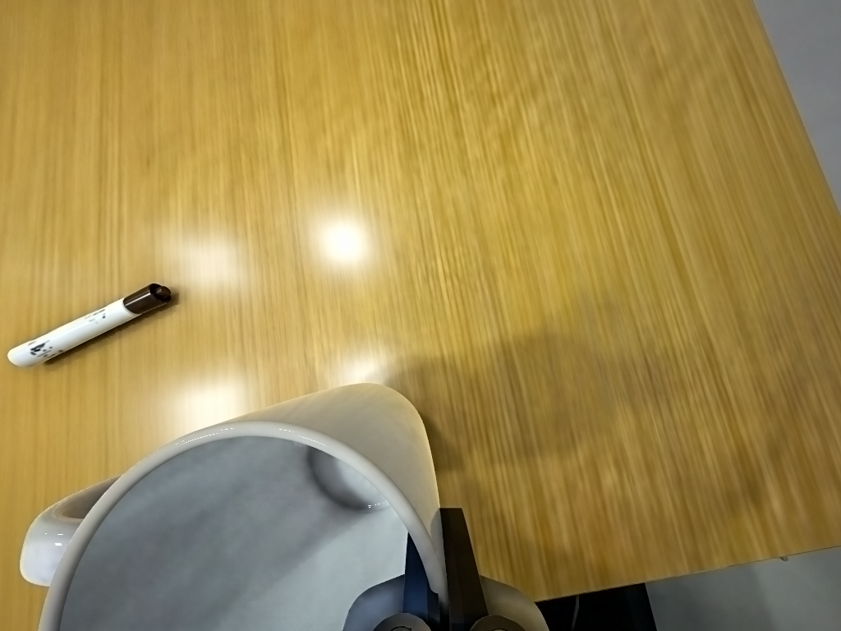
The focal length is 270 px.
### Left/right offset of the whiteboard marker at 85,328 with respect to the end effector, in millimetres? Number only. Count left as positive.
267

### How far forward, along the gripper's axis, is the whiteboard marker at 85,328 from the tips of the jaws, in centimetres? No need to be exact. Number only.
11

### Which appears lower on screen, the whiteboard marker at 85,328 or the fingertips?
the fingertips

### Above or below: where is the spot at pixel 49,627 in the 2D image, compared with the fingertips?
below

